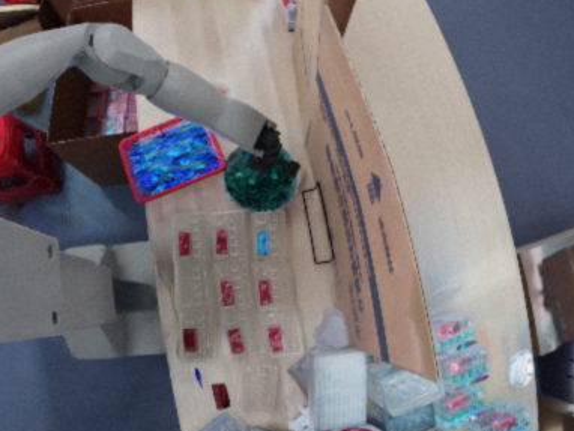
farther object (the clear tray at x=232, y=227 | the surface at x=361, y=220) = the clear tray at x=232, y=227
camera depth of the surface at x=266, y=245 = 4.0 ft
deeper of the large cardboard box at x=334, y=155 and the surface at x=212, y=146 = the surface at x=212, y=146
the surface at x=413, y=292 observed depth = 1.8 ft
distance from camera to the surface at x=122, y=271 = 5.4 ft
